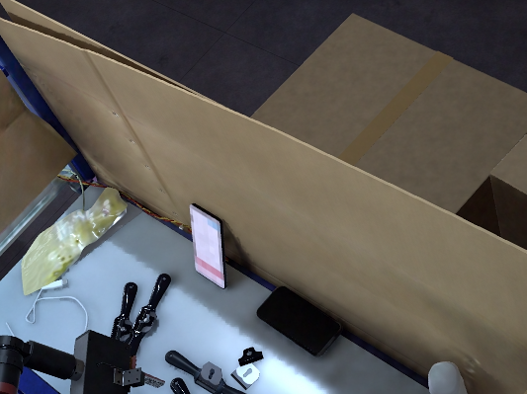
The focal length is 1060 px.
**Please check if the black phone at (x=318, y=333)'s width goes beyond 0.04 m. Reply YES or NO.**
YES

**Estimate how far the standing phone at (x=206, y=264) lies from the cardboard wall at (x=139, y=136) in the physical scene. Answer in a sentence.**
The 3D distance between the cardboard wall at (x=139, y=136) and the standing phone at (x=206, y=264) comes to 0.29 m.

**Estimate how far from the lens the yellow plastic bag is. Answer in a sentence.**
The distance from the camera to the yellow plastic bag is 2.13 m.

